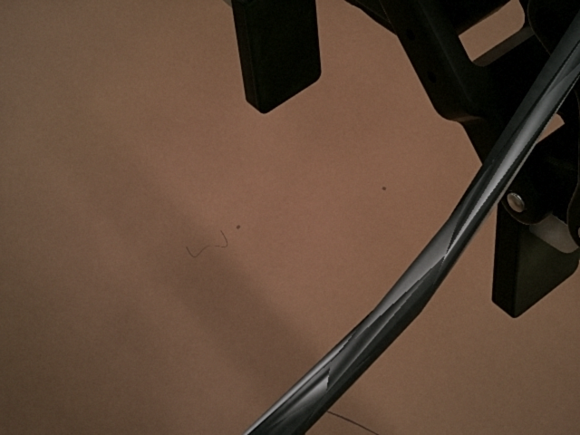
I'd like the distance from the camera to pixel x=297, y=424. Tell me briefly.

6 inches.

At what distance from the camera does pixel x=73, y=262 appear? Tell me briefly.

25 inches or so.

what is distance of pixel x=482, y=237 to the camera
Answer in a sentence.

I'd say 24 inches.

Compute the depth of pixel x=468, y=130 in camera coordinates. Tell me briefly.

9 inches.

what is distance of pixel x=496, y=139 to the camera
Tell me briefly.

Around 9 inches.

